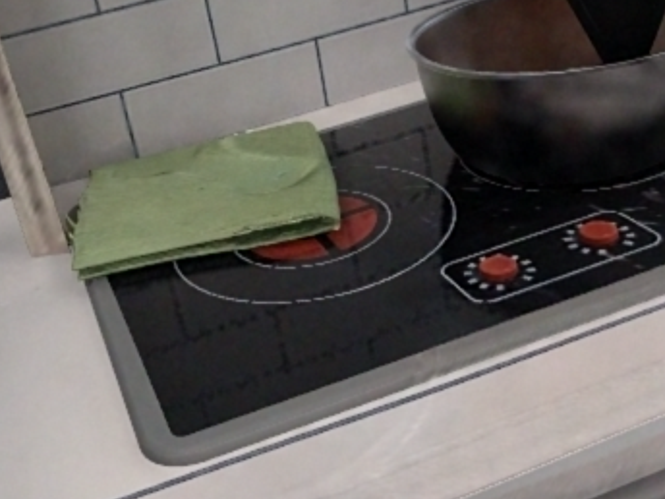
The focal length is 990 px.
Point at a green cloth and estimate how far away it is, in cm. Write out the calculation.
Pixel: (207, 211)
Edges: (73, 228), (332, 173)
Span in pixels = √((332 - 73)² + (228 - 173)²) = 265 px
Real span ≈ 10.4 cm
Distance = focal length × real span / span in pixels = 990 × 10.4 / 265 = 38.9 cm
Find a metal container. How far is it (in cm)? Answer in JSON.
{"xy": [522, 88], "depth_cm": 33.4}
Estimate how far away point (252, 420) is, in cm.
26.9
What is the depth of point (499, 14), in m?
0.430
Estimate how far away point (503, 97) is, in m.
0.340
